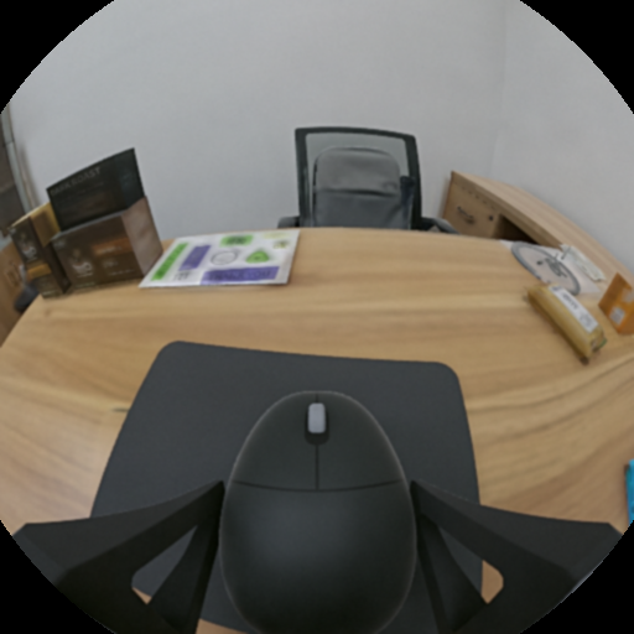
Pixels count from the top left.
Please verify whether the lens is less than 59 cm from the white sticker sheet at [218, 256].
yep
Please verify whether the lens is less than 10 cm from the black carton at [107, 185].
nope
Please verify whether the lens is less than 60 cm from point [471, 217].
nope
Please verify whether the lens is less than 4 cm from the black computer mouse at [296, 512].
nope
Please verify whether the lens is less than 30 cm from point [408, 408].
yep
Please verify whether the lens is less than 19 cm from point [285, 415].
yep
